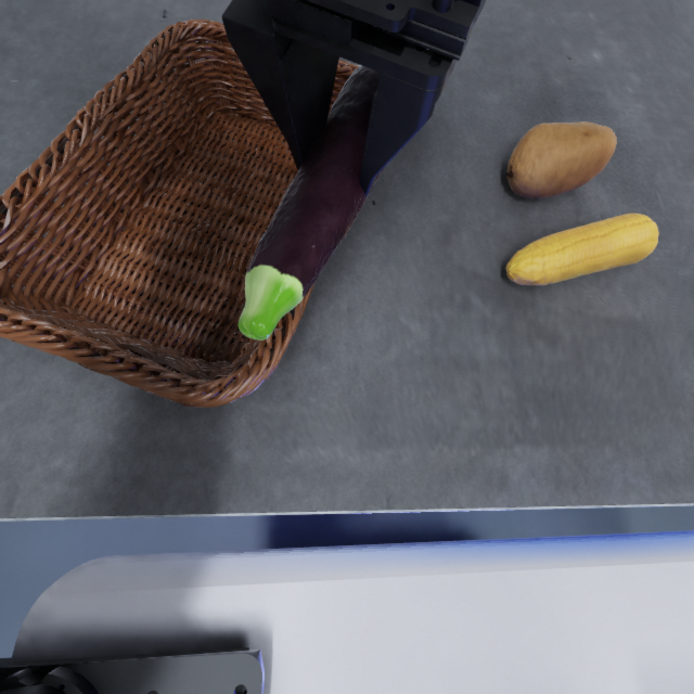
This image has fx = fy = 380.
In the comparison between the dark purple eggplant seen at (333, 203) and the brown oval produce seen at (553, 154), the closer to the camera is the dark purple eggplant.
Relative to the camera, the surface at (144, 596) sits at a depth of 8.3 inches.
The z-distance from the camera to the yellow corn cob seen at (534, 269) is 11.3 inches.
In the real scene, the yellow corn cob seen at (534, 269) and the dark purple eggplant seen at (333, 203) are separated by 7.3 inches, point to point.
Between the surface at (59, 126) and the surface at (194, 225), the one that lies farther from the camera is the surface at (59, 126).
